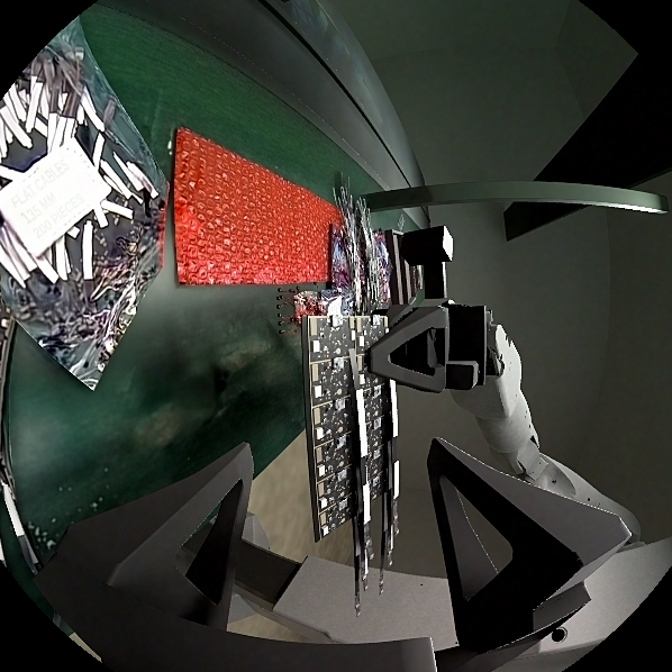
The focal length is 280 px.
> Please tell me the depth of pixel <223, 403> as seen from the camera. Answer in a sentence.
The depth of pixel <223, 403> is 9.7 inches.
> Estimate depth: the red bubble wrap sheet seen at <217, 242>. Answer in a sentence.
Seen from the camera, the red bubble wrap sheet seen at <217, 242> lies at a depth of 9.0 inches.
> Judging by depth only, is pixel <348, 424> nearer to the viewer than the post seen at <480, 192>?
Yes.
